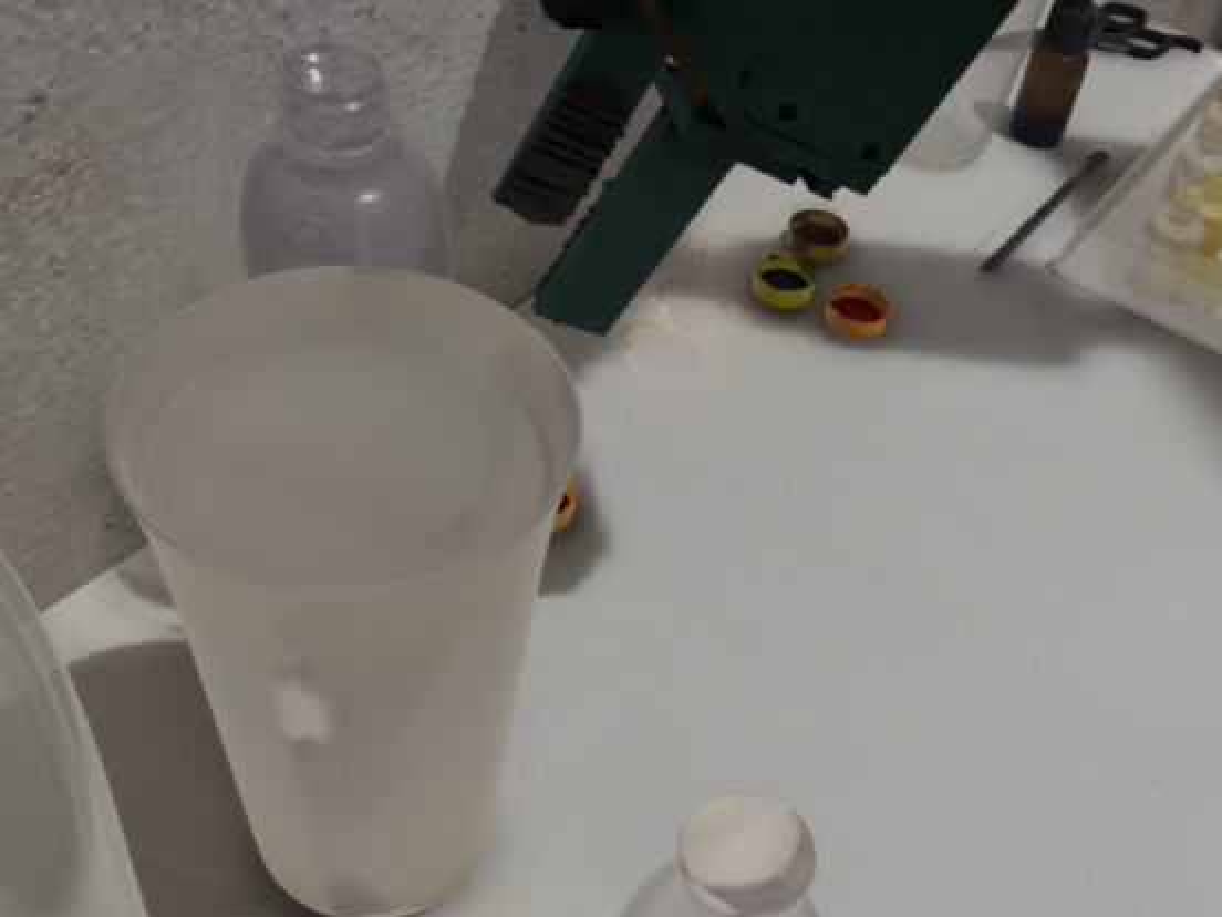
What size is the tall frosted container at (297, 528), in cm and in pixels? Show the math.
True size ~ 15.4 cm
Opposite edges: (280, 272), (495, 816)
Size in pixels = sqrt((495 - 280)**2 + (816 - 272)**2) = 585 px
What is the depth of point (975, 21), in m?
0.327
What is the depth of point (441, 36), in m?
0.455
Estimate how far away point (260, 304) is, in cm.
33.1
